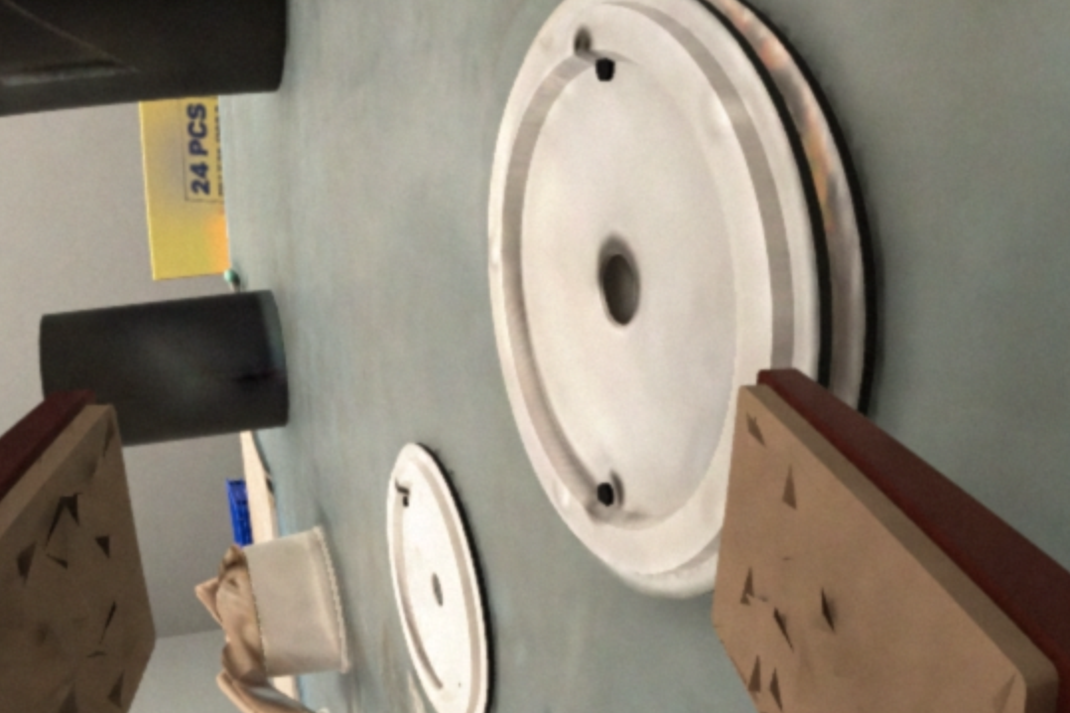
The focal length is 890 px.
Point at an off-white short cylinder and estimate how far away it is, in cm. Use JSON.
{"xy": [314, 606], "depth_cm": 45.7}
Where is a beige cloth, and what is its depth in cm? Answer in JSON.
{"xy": [235, 588], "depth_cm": 45.0}
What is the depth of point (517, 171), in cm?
15.6
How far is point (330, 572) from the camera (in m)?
0.466
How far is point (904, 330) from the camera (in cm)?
8.7
